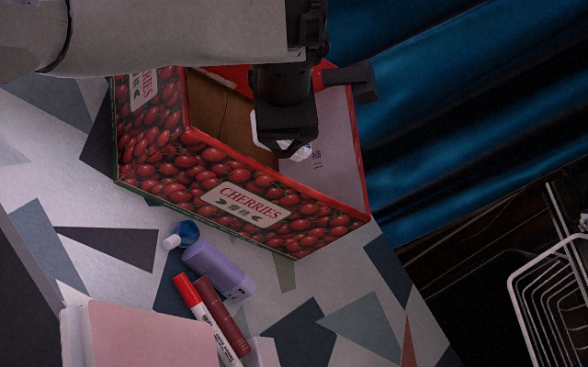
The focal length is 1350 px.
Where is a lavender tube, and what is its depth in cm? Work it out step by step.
Pixel: (228, 272)
Endpoints: (189, 246), (249, 296)
Size in the image = sqrt((249 - 189)^2 + (296 - 246)^2) = 78 px
True size ≈ 8.7 cm
Depth = focal length * true size / size in the image = 1350 * 8.7 / 78 = 150.6 cm
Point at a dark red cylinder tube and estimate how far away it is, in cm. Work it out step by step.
Pixel: (241, 350)
Endpoints: (198, 278), (245, 354)
Size in the image = sqrt((245 - 198)^2 + (354 - 278)^2) = 89 px
True size ≈ 9.7 cm
Depth = focal length * true size / size in the image = 1350 * 9.7 / 89 = 147.1 cm
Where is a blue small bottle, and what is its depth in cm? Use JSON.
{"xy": [183, 229], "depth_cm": 147.6}
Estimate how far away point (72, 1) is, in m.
1.117
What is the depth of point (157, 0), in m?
1.182
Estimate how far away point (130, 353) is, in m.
1.313
